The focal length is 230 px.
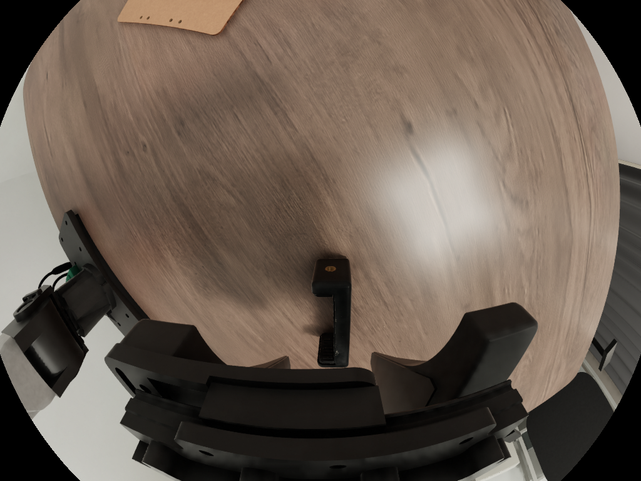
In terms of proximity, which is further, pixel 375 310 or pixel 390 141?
pixel 375 310

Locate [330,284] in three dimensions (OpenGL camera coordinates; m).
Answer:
(0.006, -0.026, -0.136)

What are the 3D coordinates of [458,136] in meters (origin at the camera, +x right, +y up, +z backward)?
(0.093, 0.070, -0.129)

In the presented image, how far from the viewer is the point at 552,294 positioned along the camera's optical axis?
0.17m

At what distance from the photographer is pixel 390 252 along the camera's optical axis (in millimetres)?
164

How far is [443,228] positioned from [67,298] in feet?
1.16

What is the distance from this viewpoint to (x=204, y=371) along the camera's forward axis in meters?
0.03

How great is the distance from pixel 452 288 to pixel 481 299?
1.57 inches

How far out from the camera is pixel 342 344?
0.15 m

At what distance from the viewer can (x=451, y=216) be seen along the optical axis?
0.15 m

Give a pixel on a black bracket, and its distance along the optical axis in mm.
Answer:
(333, 278), 140 mm

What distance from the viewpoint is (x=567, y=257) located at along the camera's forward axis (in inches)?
5.98

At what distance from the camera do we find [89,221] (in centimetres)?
17.6

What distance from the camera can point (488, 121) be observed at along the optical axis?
0.12m

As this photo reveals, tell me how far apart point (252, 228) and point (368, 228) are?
0.270 ft

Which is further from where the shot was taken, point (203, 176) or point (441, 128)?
point (203, 176)

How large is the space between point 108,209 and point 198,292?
13.2 cm

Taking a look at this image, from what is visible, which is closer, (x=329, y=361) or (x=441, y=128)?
(x=441, y=128)
